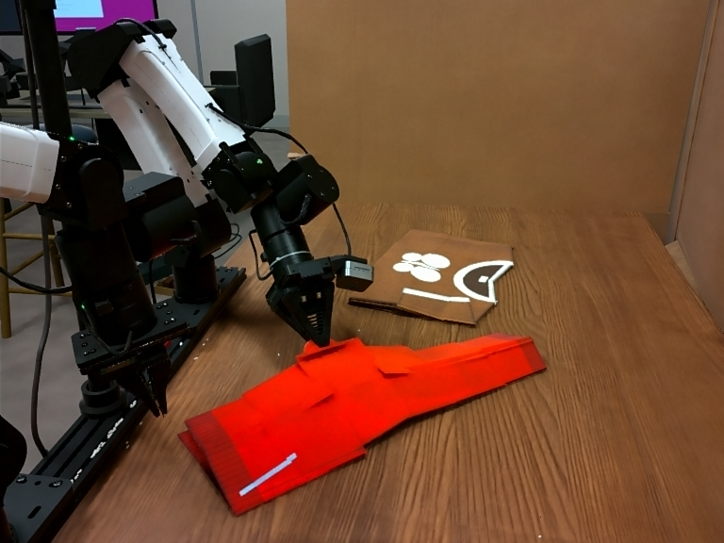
From where the picture was taken, the folded trousers located at (349, 387) are about 30.5 inches away.
By my estimate, point (455, 44) is 52.9 inches from the camera.
The real-world distance between the folded trousers located at (349, 387) and point (455, 44) is approximately 33.3 inches.
Straight-line distance, point (598, 36) to point (671, 240): 16.9 inches.
The segment joining point (9, 469) and point (378, 289) has a length of 24.8 inches.
In camera coordinates, point (378, 289) has a depth of 42.0 inches.
From where the picture was taken, point (433, 339) is about 37.7 inches away.
Point (670, 166) lies at roughly 54.3 inches from the camera.
